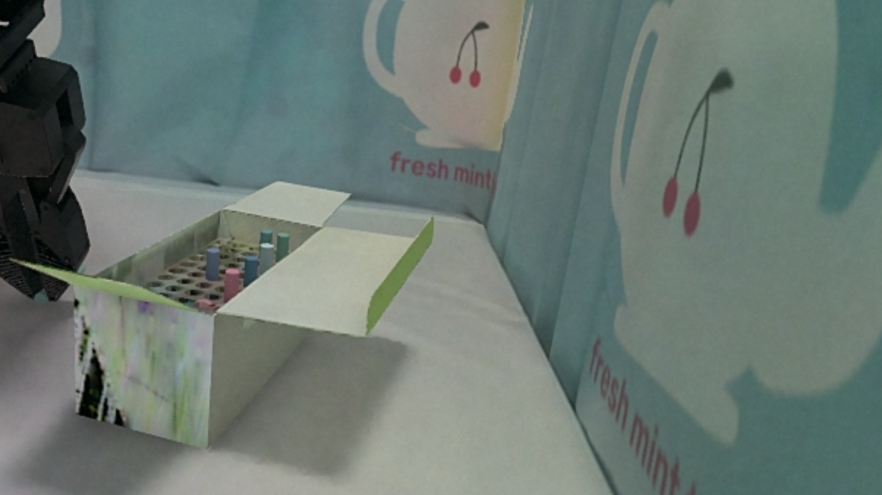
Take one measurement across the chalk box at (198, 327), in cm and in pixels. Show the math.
Physical size ≈ 18.9 cm
Edges: (74, 363), (417, 264)
Apparent size = √((417 - 74)² + (363 - 264)²) = 357 px
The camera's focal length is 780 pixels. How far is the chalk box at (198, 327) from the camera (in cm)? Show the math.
Depth = focal length · physical size / apparent size = 780 · 18.9 / 357 = 41.3 cm
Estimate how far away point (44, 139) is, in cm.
42.8
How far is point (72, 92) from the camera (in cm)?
45.3
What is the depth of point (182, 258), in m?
0.50
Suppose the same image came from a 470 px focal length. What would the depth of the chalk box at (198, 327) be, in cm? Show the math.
Depth = focal length · physical size / apparent size = 470 · 18.9 / 357 = 24.9 cm
